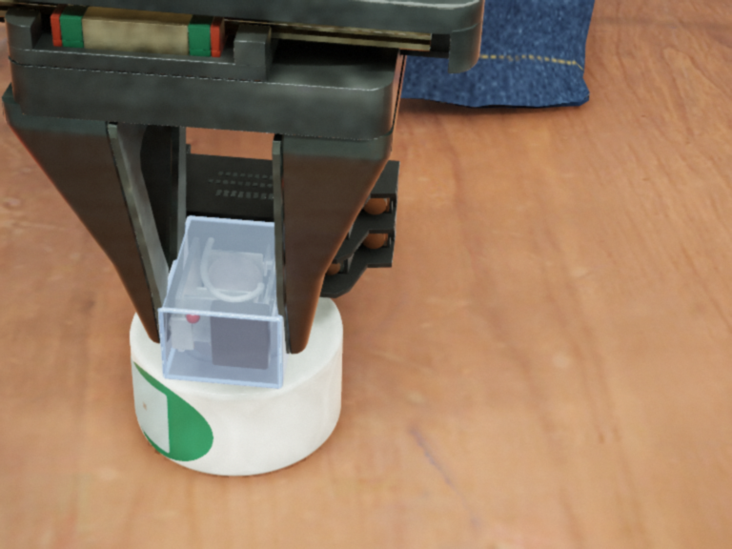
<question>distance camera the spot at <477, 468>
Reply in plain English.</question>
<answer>I'd estimate 377 mm.</answer>
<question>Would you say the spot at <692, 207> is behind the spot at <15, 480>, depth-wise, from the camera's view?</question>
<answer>yes</answer>
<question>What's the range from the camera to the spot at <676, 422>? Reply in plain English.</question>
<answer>The camera is 392 mm from the spot at <676, 422>.</answer>
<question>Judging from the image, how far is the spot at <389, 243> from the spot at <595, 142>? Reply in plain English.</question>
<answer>About 148 mm, straight-line.</answer>
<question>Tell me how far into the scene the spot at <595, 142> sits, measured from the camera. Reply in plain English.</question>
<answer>I'd say 501 mm.</answer>
